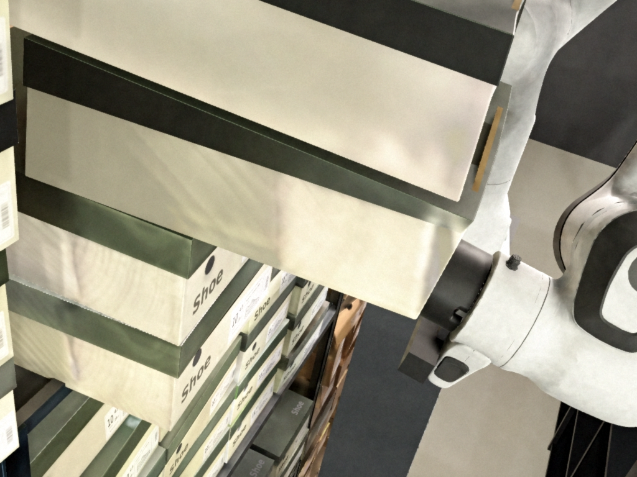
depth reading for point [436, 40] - 419 mm
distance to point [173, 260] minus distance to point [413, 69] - 150 mm
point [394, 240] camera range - 503 mm
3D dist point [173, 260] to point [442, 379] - 255 mm
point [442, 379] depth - 649 mm
